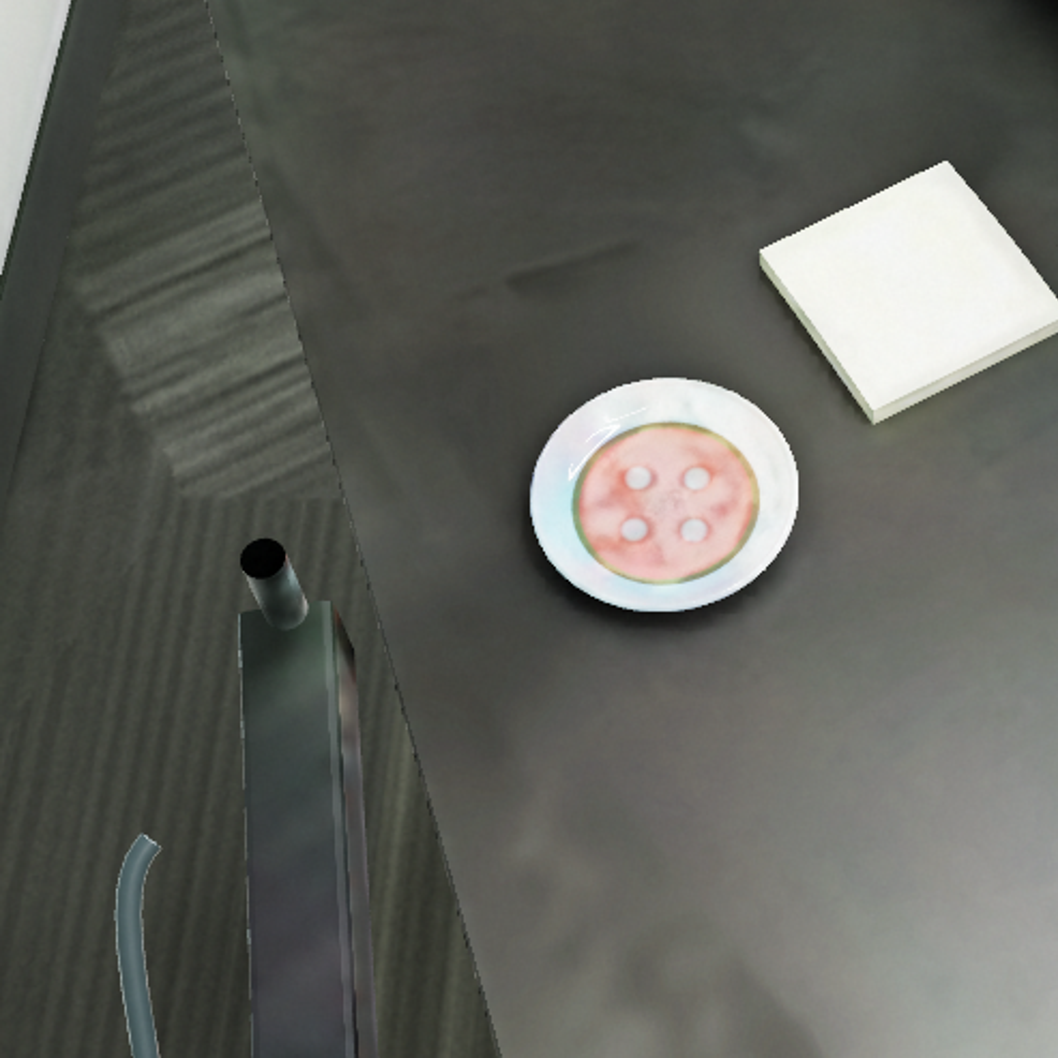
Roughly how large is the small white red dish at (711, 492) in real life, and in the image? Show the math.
True size ≈ 8.8 cm
Opposite edges: (530, 494), (797, 494)
Size in the image = 797 − 530 = 267 px
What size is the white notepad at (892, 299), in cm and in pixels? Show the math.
True size ≈ 7.9 cm
Opposite edges: (813, 339), (1011, 240)
Size in the image = √((1011 − 813)² + (339 − 240)²) = 221 px
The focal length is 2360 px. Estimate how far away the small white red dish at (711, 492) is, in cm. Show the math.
Depth = focal length × true size ÷ size in the image = 2360 × 8.8 ÷ 267 = 77.8 cm
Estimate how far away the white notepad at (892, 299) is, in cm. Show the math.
Depth = focal length × true size ÷ size in the image = 2360 × 7.9 ÷ 221 = 84.4 cm
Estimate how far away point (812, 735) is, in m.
0.734
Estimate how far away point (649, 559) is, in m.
0.767
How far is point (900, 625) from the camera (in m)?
0.753
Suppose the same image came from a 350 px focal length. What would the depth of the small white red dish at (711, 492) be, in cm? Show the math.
Depth = focal length × true size ÷ size in the image = 350 × 8.8 ÷ 267 = 11.5 cm
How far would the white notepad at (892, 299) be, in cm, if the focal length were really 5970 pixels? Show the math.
Depth = focal length × true size ÷ size in the image = 5970 × 7.9 ÷ 221 = 213.4 cm
